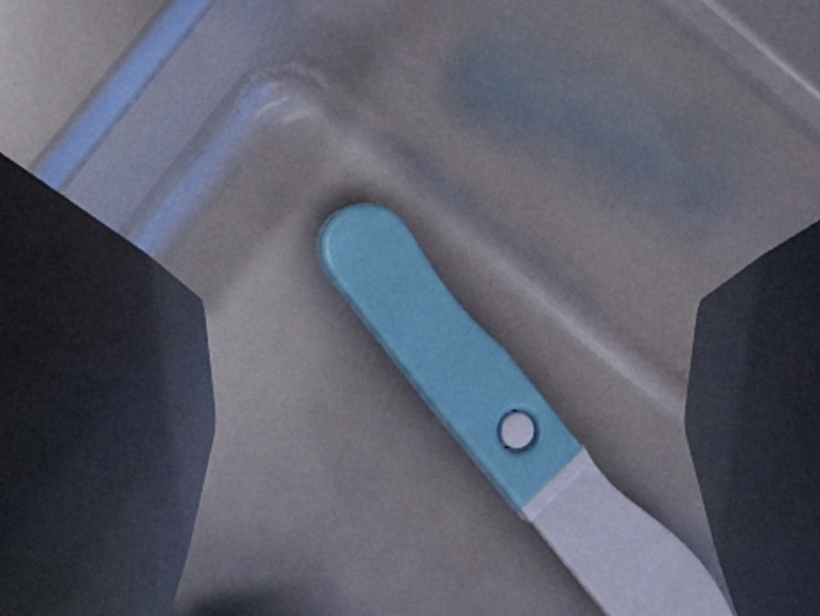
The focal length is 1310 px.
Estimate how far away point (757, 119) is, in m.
0.134
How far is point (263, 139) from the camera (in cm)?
19.6
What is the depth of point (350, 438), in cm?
19.6
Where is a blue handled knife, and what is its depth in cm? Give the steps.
Location: (399, 291)
Endpoints: (484, 475), (555, 413)
Size in the image = √((555 − 484)² + (475 − 413)²) = 94 px
Physical size ≈ 1.4 cm
Distance from the camera = focal length × physical size ÷ size in the image = 1310 × 1.4 ÷ 94 = 19.5 cm
